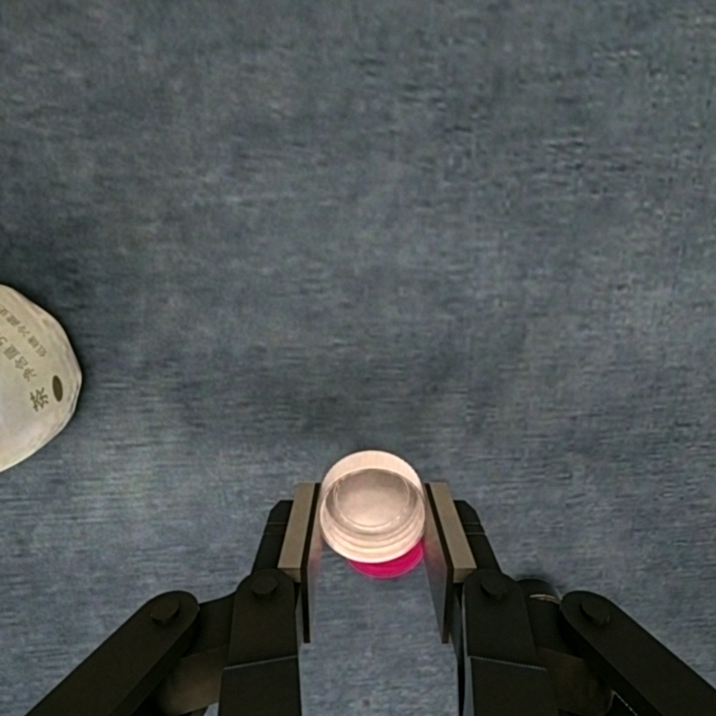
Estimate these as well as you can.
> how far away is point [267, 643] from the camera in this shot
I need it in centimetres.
8.1 centimetres.
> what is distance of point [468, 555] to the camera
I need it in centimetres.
10.3 centimetres.
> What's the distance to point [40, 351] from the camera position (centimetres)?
14.5 centimetres.
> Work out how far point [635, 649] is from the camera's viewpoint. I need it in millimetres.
80 millimetres.
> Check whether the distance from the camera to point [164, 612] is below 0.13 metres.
Yes.
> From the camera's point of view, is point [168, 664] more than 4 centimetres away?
Yes.
